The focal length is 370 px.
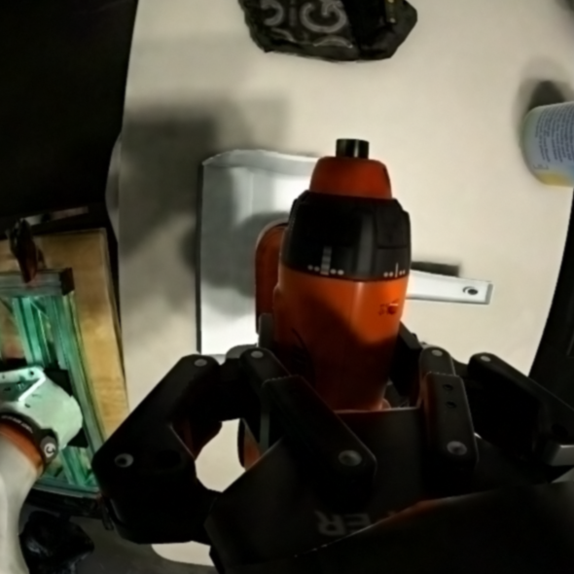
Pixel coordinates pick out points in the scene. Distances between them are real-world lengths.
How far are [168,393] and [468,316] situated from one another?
1.475ft

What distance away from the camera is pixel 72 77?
1.050m

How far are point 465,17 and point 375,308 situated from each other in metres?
0.456

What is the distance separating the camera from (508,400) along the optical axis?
0.369ft

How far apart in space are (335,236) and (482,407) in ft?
0.276

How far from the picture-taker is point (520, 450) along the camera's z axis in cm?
9.8

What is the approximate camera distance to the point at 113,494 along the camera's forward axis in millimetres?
65

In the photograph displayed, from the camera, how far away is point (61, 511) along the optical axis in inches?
25.89

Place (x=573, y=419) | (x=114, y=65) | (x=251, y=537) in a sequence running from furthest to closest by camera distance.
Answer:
(x=114, y=65)
(x=573, y=419)
(x=251, y=537)

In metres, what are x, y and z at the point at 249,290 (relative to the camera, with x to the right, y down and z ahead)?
(-0.043, 0.004, 0.421)

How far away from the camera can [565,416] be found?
0.084m

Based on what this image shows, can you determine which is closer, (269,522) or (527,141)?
(269,522)

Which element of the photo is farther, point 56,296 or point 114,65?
point 114,65

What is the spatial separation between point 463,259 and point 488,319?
9.9cm

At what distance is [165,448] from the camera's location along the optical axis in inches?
2.90

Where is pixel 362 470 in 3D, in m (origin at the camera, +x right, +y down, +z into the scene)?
(0.015, 0.036, 0.066)

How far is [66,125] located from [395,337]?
143.1cm

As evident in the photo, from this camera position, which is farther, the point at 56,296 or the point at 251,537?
the point at 56,296

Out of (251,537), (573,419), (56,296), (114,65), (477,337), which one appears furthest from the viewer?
(114,65)

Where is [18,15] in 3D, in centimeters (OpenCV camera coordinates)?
(-107.1, -114.7, 93.0)

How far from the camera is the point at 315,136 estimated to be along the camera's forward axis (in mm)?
380

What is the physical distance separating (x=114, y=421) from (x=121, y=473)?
67.4 centimetres

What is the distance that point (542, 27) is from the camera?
13.36 inches
